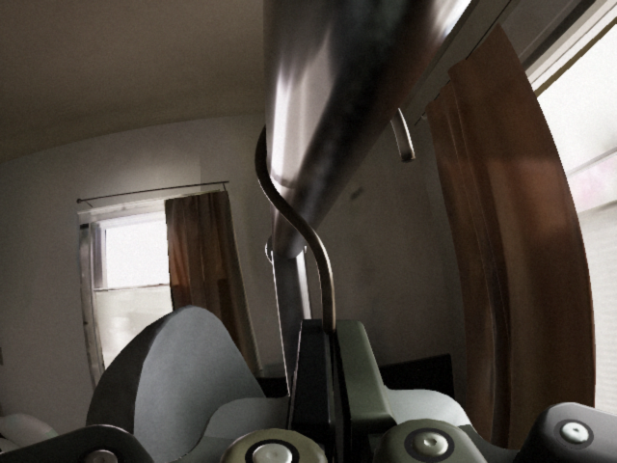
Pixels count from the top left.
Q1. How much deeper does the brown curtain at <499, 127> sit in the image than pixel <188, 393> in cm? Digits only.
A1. 78.9

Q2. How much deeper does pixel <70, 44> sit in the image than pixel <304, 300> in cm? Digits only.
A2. 86.6

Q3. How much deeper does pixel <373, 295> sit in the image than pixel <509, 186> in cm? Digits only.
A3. 85.5

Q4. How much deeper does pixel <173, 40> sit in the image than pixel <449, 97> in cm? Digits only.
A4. 20.8

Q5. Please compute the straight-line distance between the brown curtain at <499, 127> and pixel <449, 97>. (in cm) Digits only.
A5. 30.1

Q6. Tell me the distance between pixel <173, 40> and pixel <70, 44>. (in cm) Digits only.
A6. 56.8

